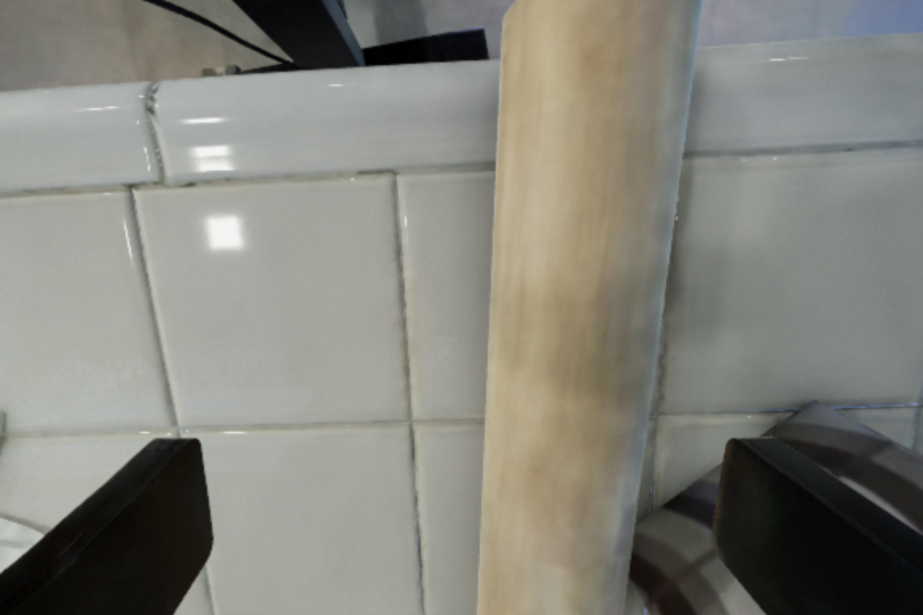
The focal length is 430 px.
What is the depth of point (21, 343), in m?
0.19
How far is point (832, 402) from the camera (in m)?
0.19
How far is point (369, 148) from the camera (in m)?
0.17
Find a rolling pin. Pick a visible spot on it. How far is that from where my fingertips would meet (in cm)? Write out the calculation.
Where the fingertips would meet: pixel (457, 446), depth: about 8.3 cm
Rolling pin: pixel (539, 607), depth: about 14.7 cm
Ahead = object depth - fingertip depth = 14.7 - 8.3 = 6.4 cm
Right of the fingertips: about 3.3 cm
Down from the fingertips: about 7.9 cm
Total distance = sqrt(ahead^2 + right^2 + down^2) = sqrt(6.4^2 + 3.3^2 + 7.9^2) = 10.7 cm
